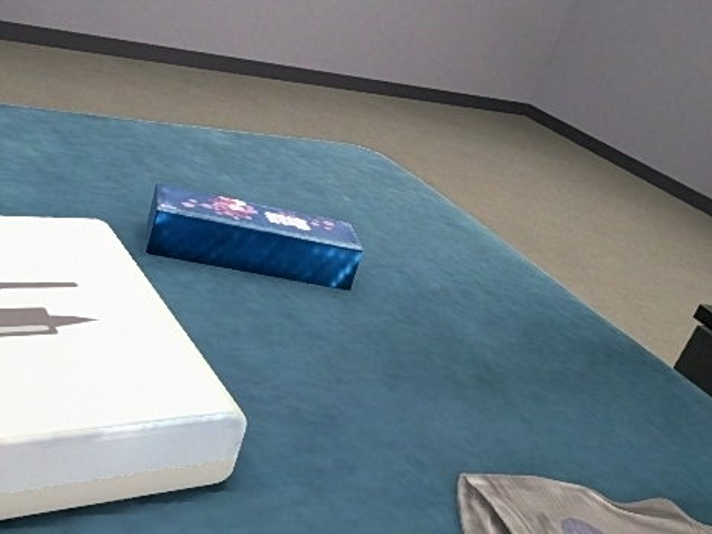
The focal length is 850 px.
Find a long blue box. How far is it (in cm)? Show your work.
Pixel: (232, 247)
Edges: (149, 217), (360, 260)
Span in pixels = sqrt((360 - 149)^2 + (260 - 217)^2) = 215 px
Real span ≈ 16.3 cm
Distance = focal length * real span / span in pixels = 850 * 16.3 / 215 = 64.4 cm
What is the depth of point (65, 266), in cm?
47.1
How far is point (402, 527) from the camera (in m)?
0.43
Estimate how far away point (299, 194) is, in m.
0.82
